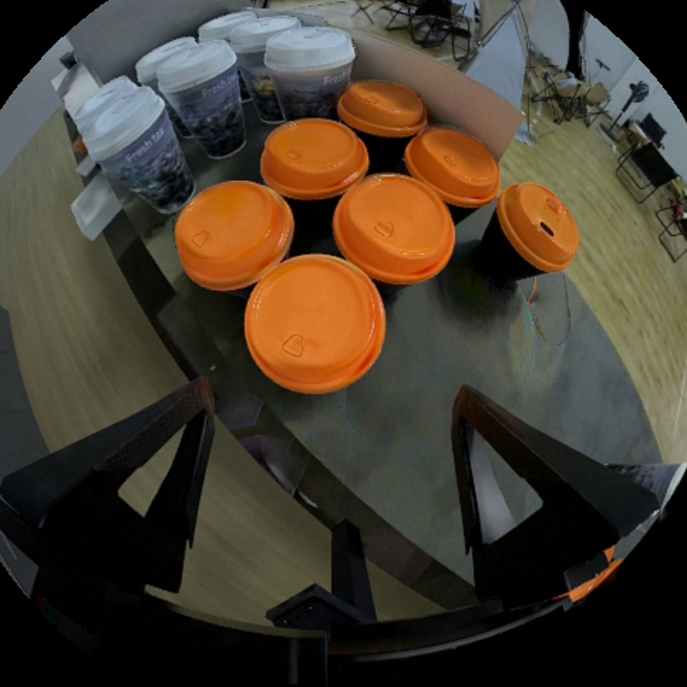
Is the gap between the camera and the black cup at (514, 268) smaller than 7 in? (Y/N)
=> N
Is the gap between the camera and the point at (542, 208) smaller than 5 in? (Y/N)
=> N
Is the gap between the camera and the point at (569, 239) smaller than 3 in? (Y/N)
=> N
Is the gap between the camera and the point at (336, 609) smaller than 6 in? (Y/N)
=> N
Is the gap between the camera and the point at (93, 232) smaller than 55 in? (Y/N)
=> Y
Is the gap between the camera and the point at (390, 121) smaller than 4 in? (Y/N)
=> N
